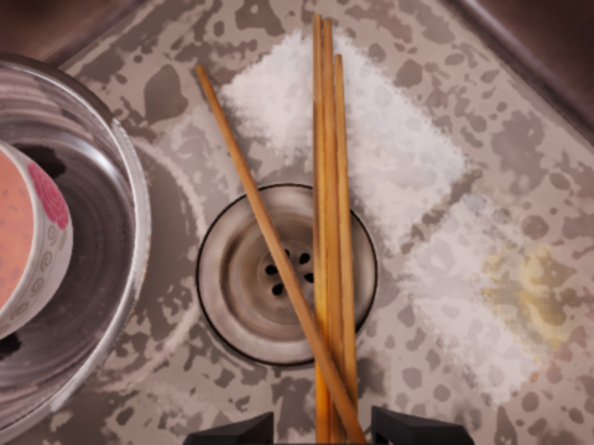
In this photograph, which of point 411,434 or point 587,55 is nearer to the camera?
point 411,434

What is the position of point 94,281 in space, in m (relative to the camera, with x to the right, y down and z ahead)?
(-0.125, 0.037, 0.253)

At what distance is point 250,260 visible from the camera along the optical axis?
0.953 feet

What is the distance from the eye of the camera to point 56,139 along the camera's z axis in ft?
0.869

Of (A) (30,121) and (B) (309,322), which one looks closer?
(B) (309,322)

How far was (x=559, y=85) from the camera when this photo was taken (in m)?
0.250

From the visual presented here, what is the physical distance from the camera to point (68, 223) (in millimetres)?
223

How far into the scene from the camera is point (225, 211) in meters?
0.262

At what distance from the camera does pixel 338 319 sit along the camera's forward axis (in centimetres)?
23.4

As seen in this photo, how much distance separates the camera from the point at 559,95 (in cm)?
25.2

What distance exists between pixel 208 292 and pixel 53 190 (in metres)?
0.102

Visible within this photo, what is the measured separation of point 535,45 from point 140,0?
26.9 centimetres

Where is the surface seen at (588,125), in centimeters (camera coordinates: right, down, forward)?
(18.9, -6.3, 24.8)

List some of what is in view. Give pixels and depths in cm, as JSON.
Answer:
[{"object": "wooden chopstick", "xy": [337, 308], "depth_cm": 23.5}]

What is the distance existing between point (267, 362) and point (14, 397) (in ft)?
0.458

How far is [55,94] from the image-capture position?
23.1 centimetres

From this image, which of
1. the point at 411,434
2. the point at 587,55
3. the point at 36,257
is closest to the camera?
the point at 411,434

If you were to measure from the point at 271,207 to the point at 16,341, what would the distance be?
6.87 inches
